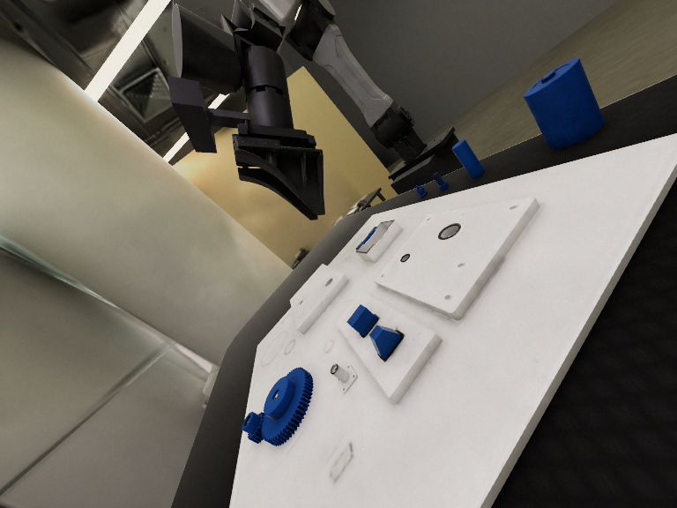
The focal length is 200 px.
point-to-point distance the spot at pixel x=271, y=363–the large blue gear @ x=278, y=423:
13.4 centimetres
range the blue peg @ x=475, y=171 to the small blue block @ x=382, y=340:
24.4 centimetres
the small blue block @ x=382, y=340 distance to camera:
13.9 centimetres
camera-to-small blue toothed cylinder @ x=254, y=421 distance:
19.3 centimetres
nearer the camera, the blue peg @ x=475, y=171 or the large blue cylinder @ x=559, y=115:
The large blue cylinder
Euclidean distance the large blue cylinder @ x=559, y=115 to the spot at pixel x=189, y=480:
55.3 centimetres
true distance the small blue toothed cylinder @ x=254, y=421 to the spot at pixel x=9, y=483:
117.0 centimetres
